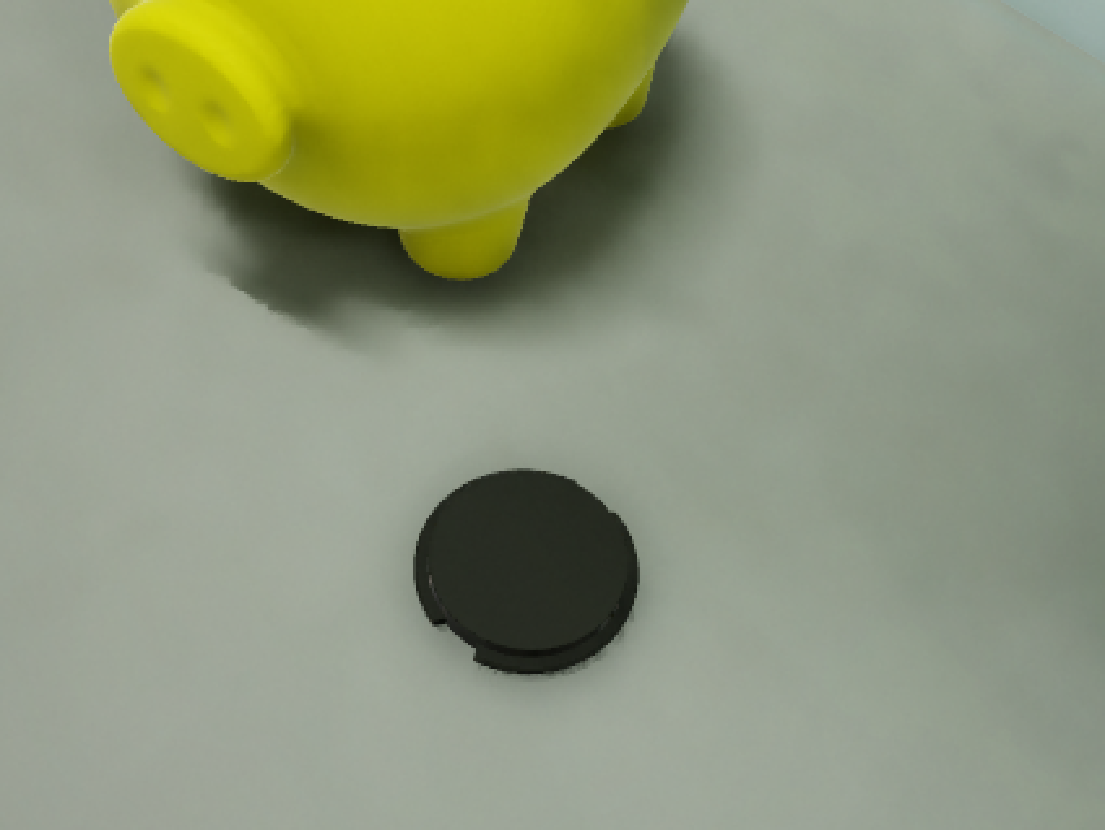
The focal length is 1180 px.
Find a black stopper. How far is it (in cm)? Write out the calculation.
Location: (477, 552)
Opposite edges: (442, 501), (610, 640)
Span in the image = √((610 − 442)² + (640 − 501)²) = 218 px
Actual span ≈ 3.3 cm
Depth = focal length × actual span ÷ span in the image = 1180 × 3.3 ÷ 218 = 17.9 cm
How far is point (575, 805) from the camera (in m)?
0.164
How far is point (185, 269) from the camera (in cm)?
20.7
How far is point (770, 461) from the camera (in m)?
0.199
